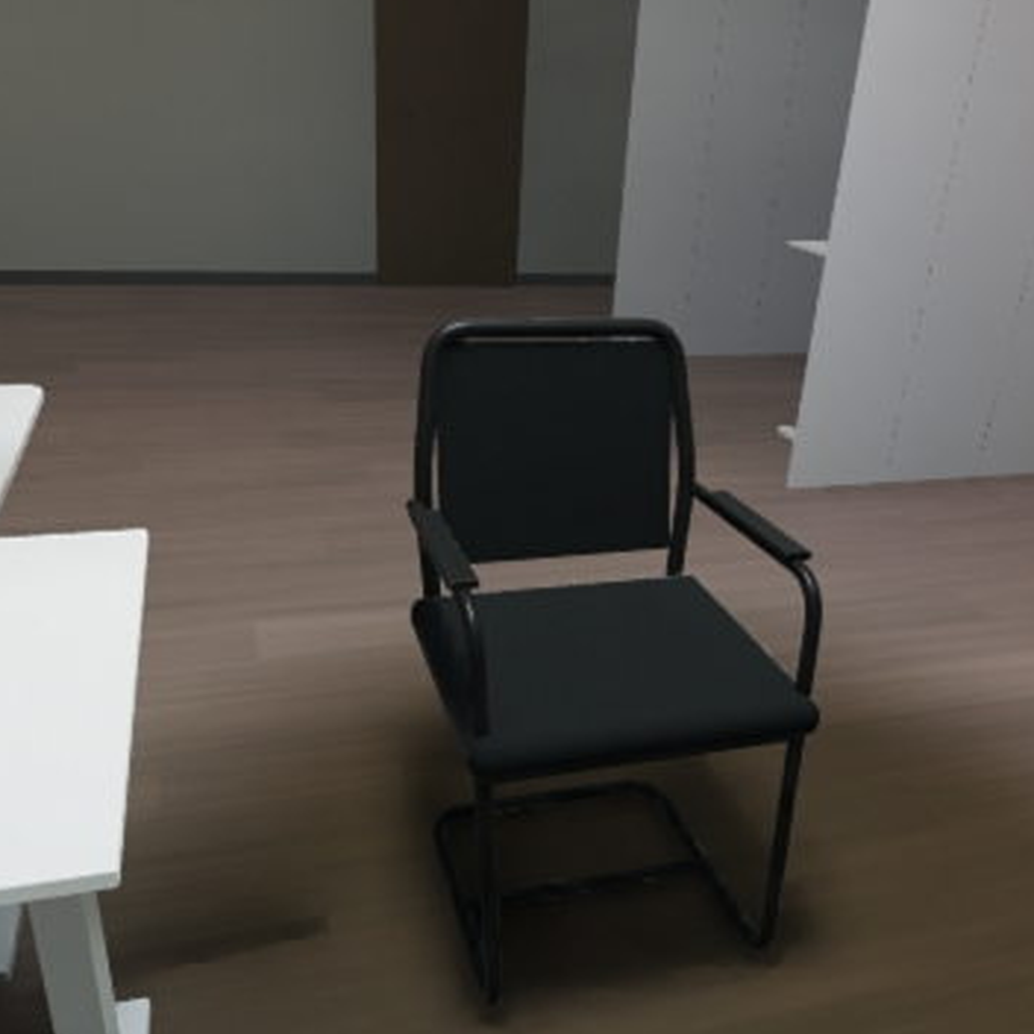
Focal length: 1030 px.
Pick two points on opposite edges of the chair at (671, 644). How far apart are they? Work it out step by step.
True size ≈ 57.4 cm
Edges: (429, 668), (822, 630)
Size in pixels = √((822 - 429)² + (668 - 630)²) = 395 px
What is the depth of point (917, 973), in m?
1.67
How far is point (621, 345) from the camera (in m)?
1.75
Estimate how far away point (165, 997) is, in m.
1.54
